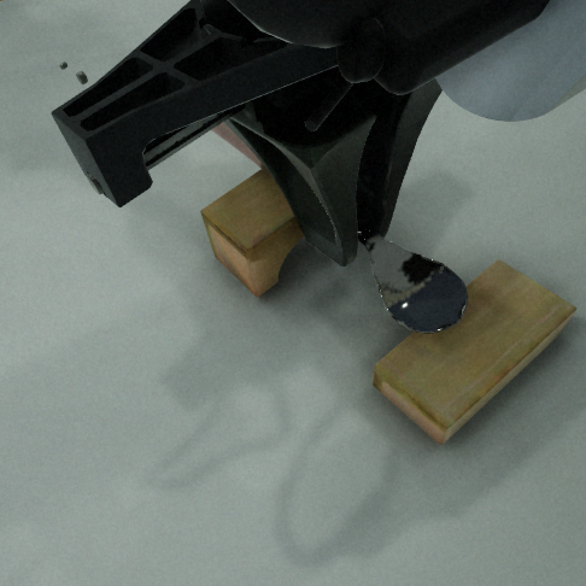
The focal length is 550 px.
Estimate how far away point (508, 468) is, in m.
0.167
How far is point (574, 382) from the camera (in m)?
0.177
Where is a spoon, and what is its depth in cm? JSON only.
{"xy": [414, 303], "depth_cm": 18.4}
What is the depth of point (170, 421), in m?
0.197
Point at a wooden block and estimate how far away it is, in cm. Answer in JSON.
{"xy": [438, 367], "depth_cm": 17.2}
